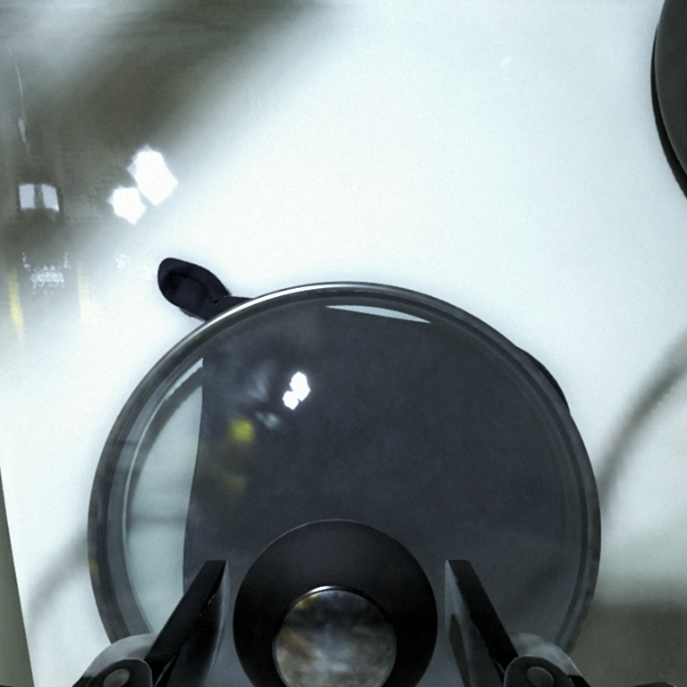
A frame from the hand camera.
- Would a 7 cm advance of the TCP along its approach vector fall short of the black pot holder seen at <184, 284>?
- no
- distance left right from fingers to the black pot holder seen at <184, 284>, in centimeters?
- left by 6 cm
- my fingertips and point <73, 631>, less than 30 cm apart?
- yes
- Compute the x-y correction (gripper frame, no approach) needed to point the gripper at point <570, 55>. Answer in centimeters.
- right by 10 cm; up by 20 cm
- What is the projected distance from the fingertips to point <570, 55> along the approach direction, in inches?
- 3 in
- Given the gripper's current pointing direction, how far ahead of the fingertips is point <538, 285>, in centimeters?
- 6 cm
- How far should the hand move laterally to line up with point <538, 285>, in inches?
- right by 3 in
